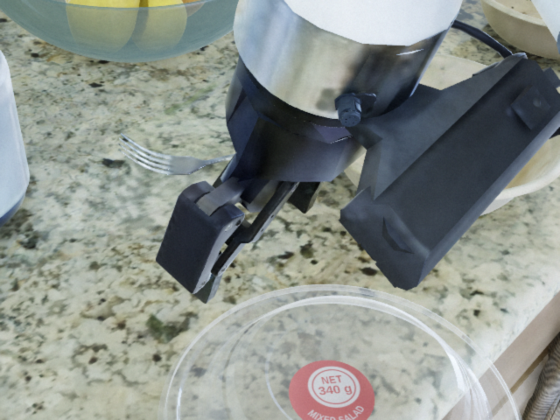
Prompt: In this picture, how far from the camera is the spot at (x=261, y=222)?
Response: Approximately 45.5 cm

Prompt: Please report the distance between the lens and the silver fork located at (x=187, y=168).
Response: Approximately 72.7 cm

Prompt: How far is the spot at (x=35, y=58) from me, looking through this camera?
Response: Approximately 85.1 cm

Prompt: Could you check if the spot at (x=277, y=197) is closer to the camera than 90 cm? True or false?
Response: True

Prompt: please estimate depth for the spot at (x=241, y=87)
Response: Approximately 41.7 cm

Prompt: Work out how far the spot at (x=241, y=87) is from the silver fork located at (x=187, y=168).
Response: Approximately 31.6 cm

